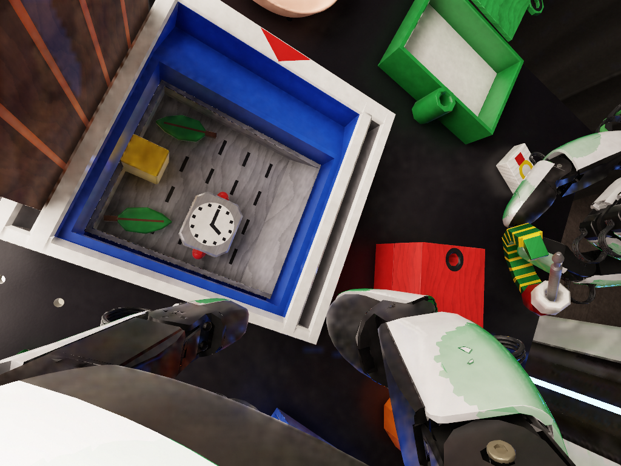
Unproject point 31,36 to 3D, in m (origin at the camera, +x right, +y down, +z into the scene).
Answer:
(-0.079, -0.056, 0.100)

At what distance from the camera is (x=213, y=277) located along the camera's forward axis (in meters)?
0.202

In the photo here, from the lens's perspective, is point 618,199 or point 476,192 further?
point 476,192

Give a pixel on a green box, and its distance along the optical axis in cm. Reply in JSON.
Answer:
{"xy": [473, 90], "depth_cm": 31.9}

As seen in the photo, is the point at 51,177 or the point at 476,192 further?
the point at 476,192

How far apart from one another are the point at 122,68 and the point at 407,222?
22.2cm

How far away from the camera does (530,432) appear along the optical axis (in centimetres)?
5.6

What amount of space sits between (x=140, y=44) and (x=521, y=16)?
0.316 metres

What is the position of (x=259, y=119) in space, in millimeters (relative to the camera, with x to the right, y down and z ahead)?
(-30, -67, 206)

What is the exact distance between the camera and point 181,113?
0.690 ft

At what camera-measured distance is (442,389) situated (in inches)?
2.63

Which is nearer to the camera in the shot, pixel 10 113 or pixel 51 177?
pixel 10 113

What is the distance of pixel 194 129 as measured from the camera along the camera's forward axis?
0.209 meters

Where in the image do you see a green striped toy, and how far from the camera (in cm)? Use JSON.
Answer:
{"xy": [531, 237], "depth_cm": 23.7}

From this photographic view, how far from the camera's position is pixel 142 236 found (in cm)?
19.9

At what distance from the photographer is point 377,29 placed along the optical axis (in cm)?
29.0

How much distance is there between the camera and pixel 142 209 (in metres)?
0.196

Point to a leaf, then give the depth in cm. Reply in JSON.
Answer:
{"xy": [132, 223], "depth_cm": 19.4}

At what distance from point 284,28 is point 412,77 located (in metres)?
0.106

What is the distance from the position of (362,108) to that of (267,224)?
0.315ft
